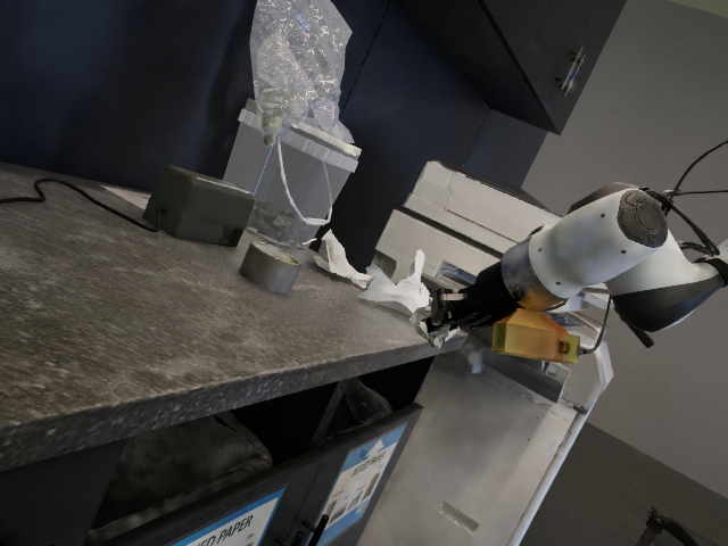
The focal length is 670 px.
1. Relative to the crumpled white tissue near (439, 340), how far back does the cabinet door near (356, 476) sit? (in mm) Tell me briefly.
Approximately 213 mm.
2. Tell me the distance from the viewpoint to the clear plastic bag near (306, 85). (in mm) Tell me briefly.
Estimated at 1320 mm.
3. closer to camera: the point at (138, 411) or the point at (320, 395)? Answer in a sentence.
The nearer one is the point at (138, 411).
